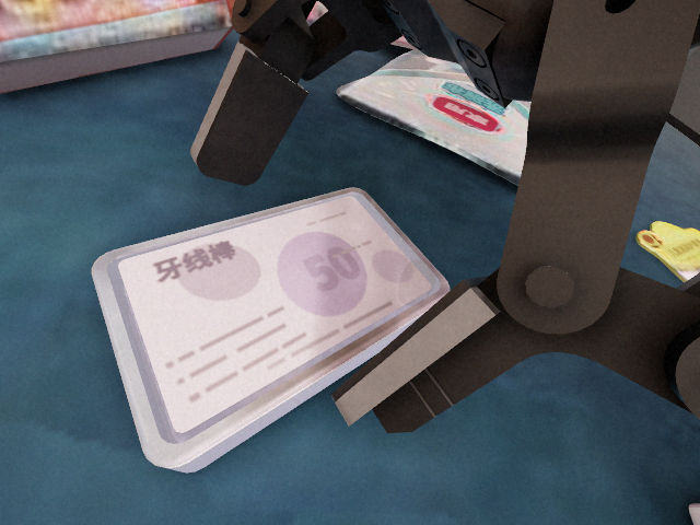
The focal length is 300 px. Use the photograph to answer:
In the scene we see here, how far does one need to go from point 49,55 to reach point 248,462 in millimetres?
188

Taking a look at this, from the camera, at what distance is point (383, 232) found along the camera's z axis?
0.108m

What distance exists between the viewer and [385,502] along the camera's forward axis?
80 millimetres

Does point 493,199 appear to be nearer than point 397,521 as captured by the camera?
No

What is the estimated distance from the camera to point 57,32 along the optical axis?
0.130 metres

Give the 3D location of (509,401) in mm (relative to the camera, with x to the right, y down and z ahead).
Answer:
(57, 50, 106)

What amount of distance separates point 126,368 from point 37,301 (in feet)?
0.177

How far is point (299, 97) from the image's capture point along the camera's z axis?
9.2cm

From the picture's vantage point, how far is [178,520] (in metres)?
0.069

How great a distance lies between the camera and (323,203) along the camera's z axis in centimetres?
10.9

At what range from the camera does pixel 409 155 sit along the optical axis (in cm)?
19.2

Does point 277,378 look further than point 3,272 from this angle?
No

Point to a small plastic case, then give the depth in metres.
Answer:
[205,377], 0.066 metres

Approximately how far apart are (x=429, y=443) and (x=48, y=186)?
0.166 m

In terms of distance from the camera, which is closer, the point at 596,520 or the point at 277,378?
the point at 277,378

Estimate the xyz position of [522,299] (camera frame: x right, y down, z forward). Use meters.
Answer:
(0.023, 0.005, 0.039)

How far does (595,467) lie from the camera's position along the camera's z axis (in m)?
0.099

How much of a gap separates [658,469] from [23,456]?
0.189 metres
